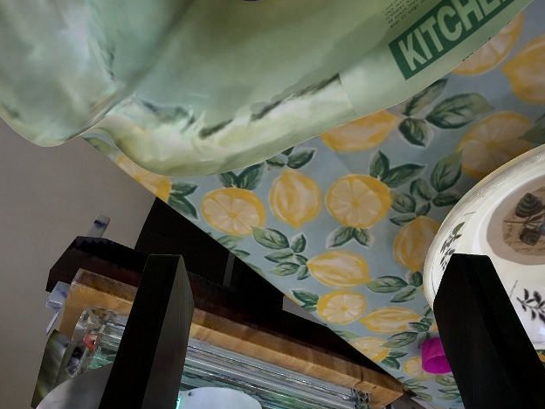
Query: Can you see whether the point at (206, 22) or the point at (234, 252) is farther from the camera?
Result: the point at (234, 252)
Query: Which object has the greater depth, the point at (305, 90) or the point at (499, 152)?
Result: the point at (499, 152)
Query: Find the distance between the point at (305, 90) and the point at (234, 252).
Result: roughly 0.388 m
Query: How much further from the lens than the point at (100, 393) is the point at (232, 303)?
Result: roughly 0.659 m
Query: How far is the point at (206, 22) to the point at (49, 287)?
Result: roughly 0.563 m
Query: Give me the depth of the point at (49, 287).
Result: roughly 0.659 m
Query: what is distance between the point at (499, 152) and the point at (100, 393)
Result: roughly 0.454 m
